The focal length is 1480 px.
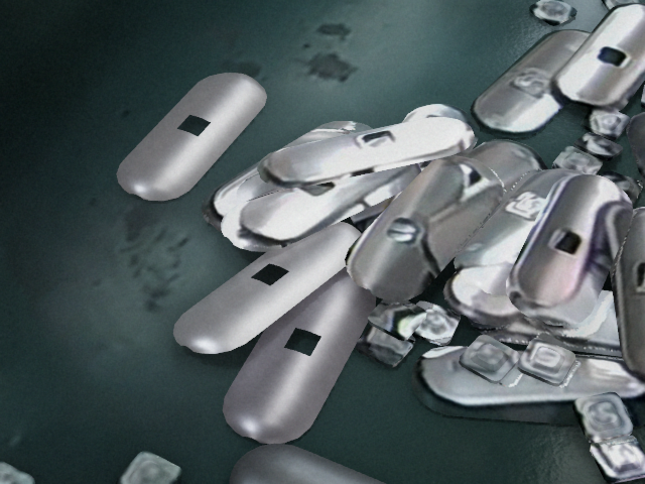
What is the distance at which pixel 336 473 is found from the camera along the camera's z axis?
0.297 metres

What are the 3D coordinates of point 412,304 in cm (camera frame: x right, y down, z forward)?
(2.0, 1.4, 33.0)

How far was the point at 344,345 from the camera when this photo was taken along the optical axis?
32.3 centimetres

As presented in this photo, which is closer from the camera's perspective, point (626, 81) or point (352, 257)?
point (352, 257)

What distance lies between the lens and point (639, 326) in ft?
1.062

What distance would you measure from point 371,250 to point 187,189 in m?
0.053

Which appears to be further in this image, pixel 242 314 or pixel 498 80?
pixel 498 80

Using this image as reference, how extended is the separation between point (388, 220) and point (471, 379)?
46mm

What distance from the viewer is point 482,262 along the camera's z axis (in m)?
0.331

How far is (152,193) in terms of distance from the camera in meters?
0.355

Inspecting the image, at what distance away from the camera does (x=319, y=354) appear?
31.9 cm

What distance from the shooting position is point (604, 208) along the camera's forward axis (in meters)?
0.344

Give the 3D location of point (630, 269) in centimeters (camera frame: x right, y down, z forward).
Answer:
(7.0, 0.6, 33.6)

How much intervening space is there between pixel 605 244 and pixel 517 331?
3.0 cm

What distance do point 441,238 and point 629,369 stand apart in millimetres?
52

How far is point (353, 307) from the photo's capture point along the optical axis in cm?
33.0

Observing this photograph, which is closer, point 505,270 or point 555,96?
point 505,270
